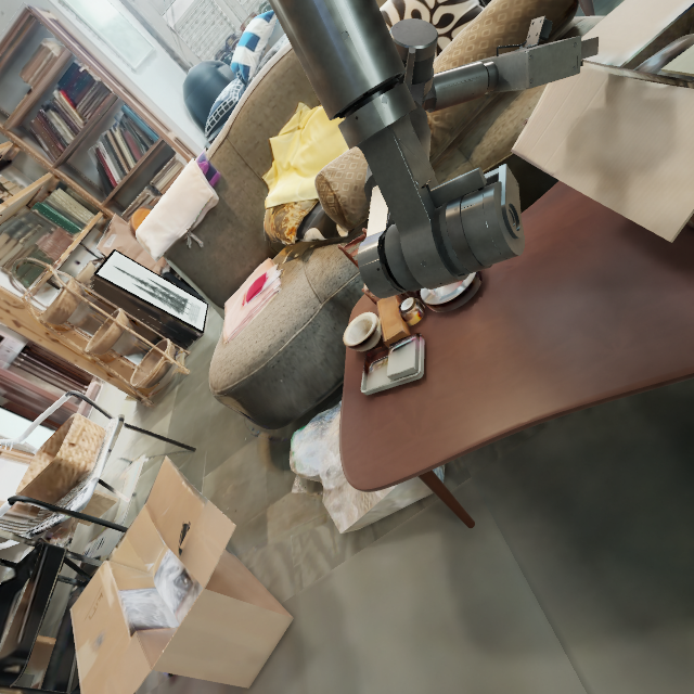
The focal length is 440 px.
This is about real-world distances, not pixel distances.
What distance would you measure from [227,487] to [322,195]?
137.2 centimetres

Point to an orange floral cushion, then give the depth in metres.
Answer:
(293,229), 1.591 metres

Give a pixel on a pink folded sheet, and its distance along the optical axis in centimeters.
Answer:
[233,316], 179.2 centimeters

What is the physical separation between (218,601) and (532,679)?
788 millimetres

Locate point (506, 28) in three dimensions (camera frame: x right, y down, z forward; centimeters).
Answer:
(46.0, -91.5, 125.1)

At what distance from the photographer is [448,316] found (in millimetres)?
1050

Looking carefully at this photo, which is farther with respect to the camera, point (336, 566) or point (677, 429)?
point (336, 566)

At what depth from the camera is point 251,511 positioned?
5.850 ft

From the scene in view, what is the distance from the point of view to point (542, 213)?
1.04 m

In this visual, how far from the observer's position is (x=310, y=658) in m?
1.22

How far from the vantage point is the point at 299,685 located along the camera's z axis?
119.6cm

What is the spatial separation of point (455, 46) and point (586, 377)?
112.7cm

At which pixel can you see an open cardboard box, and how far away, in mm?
(214, 631), 1198 mm

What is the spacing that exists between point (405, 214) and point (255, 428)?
6.214 ft

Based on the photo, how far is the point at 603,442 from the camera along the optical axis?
1.04 meters

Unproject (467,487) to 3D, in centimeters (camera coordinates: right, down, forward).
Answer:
(33.6, 39.0, 120.9)

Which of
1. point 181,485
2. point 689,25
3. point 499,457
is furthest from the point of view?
point 181,485

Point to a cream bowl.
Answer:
(358, 331)

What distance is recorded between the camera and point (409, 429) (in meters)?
0.92

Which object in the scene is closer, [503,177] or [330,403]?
[503,177]

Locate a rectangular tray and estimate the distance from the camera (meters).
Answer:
[390, 360], 1.054 meters

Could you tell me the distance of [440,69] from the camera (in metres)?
1.31
